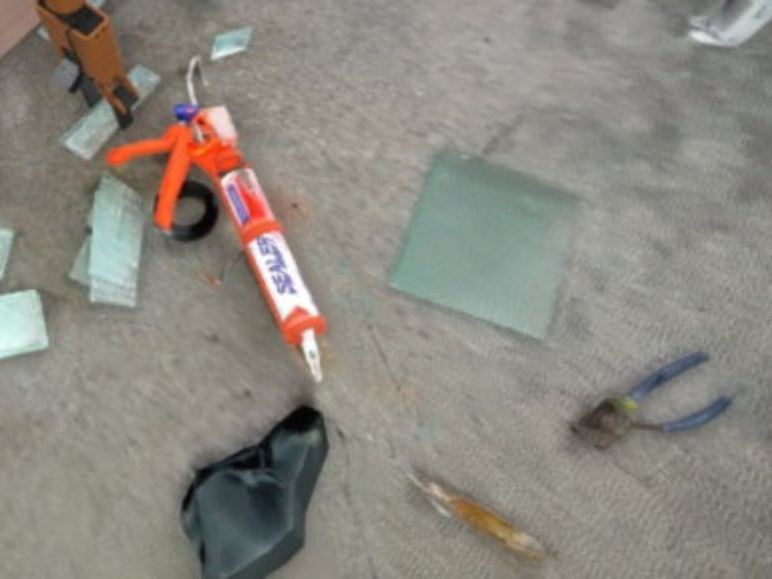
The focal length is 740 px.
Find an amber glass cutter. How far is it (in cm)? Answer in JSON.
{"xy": [501, 529], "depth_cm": 81.1}
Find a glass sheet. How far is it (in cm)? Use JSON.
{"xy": [507, 282], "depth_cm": 92.8}
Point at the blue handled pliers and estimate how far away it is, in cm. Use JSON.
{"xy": [594, 423], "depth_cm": 86.1}
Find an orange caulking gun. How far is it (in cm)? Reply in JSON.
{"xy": [216, 157], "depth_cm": 93.8}
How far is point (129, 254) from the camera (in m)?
0.916
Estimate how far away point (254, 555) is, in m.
0.768
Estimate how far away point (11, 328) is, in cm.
87.2
